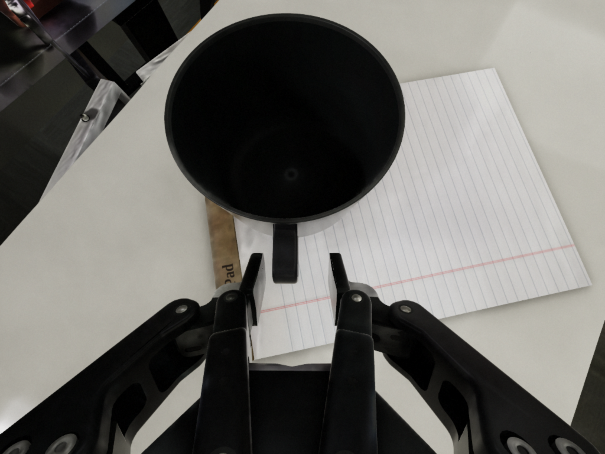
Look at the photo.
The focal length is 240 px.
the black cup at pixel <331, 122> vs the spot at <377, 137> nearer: spot at <377, 137>
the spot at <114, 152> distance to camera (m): 0.221
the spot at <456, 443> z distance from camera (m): 0.071
